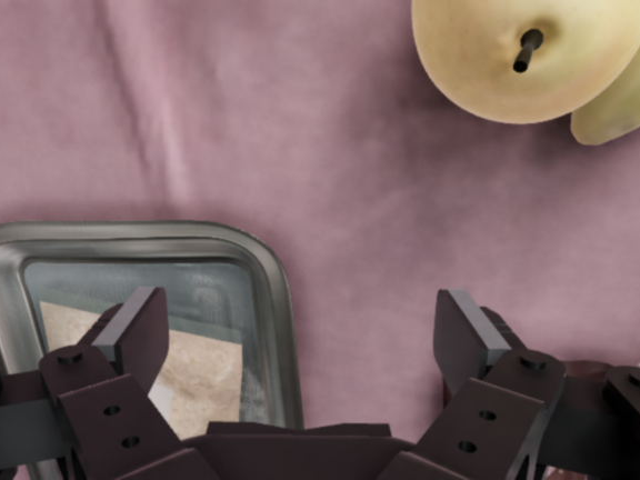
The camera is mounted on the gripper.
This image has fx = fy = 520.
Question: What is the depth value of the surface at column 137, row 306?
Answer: approx. 0.131 metres

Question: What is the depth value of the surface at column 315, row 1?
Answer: approx. 0.216 metres

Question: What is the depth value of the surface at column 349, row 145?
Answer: approx. 0.236 metres

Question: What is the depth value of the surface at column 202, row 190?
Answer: approx. 0.256 metres

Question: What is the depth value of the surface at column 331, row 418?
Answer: approx. 0.294 metres

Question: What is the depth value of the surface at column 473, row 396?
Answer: approx. 0.086 metres

